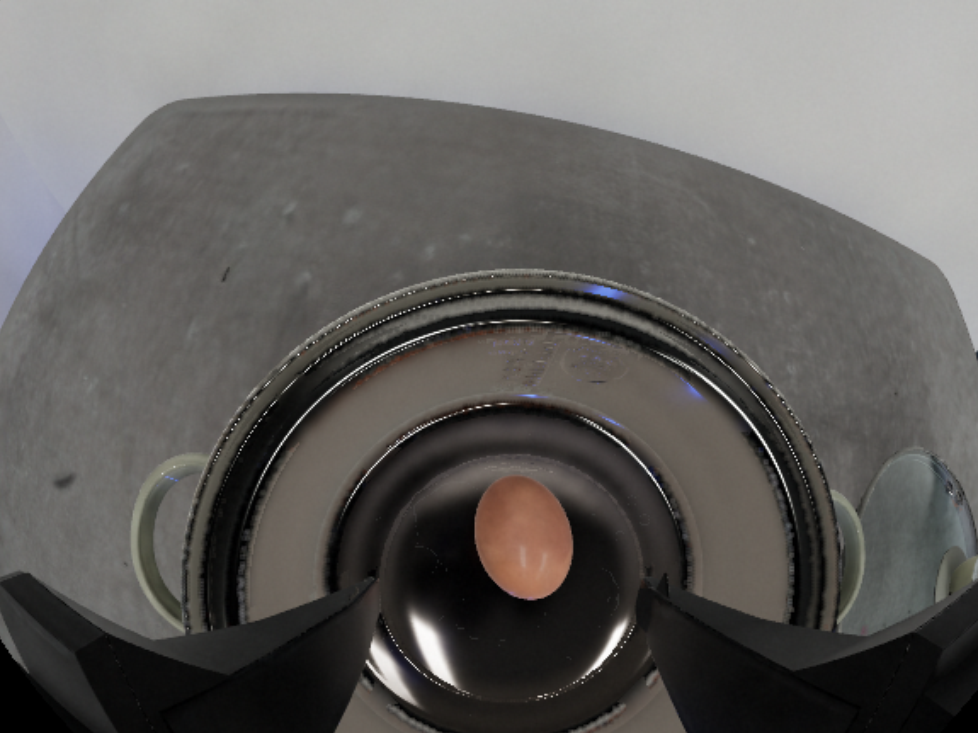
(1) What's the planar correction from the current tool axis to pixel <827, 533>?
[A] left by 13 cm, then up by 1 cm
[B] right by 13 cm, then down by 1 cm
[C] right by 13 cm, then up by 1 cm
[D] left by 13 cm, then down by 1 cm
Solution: [B] right by 13 cm, then down by 1 cm
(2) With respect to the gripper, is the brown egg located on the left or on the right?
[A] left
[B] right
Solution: [B] right
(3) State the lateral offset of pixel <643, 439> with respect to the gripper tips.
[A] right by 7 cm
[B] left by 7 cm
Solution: [A] right by 7 cm
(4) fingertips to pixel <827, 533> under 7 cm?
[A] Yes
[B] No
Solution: [B] No
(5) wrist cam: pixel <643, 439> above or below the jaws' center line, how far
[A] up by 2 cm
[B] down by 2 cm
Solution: [A] up by 2 cm
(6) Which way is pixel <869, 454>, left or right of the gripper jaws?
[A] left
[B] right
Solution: [B] right
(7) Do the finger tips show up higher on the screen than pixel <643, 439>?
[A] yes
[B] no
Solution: [B] no
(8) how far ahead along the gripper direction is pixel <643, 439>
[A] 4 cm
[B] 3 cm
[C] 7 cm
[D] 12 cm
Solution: [D] 12 cm
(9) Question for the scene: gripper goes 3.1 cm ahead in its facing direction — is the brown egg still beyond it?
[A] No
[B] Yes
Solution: [B] Yes
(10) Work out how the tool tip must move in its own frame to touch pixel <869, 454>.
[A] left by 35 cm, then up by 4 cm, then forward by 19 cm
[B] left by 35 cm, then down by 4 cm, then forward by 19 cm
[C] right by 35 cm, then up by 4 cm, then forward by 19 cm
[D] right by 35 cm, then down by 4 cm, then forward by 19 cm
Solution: [D] right by 35 cm, then down by 4 cm, then forward by 19 cm
